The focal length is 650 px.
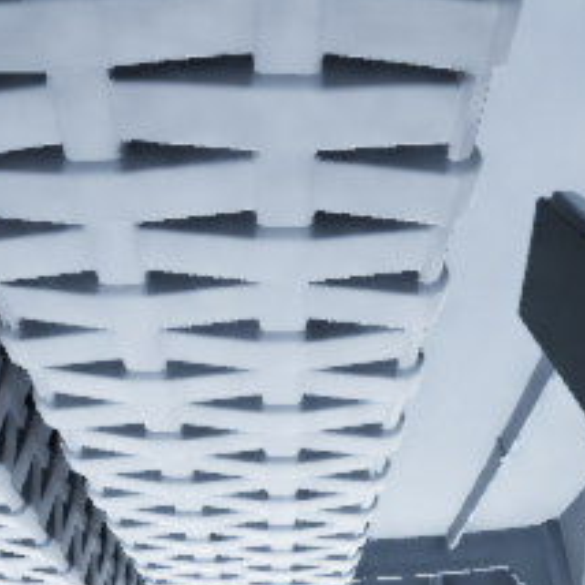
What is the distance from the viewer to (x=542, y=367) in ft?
0.66

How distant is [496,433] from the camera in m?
0.24

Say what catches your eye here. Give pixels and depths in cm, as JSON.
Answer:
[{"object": "grey table leg", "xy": [271, 124], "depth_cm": 5.4}]

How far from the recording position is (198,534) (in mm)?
138

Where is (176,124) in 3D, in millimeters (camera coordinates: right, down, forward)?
(-10, -15, 54)

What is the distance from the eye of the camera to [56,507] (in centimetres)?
14.9

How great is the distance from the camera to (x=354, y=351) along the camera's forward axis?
82 mm

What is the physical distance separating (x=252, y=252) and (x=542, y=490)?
0.910 ft

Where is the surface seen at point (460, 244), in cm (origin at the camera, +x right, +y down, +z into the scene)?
(4.3, -1.2, 16.3)

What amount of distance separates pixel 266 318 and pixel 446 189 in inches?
1.09

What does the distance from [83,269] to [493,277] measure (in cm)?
13.0

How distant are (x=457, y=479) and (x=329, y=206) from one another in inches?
9.44

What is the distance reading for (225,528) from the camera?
0.14 metres

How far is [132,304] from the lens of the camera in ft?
0.24

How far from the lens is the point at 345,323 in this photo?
0.263ft
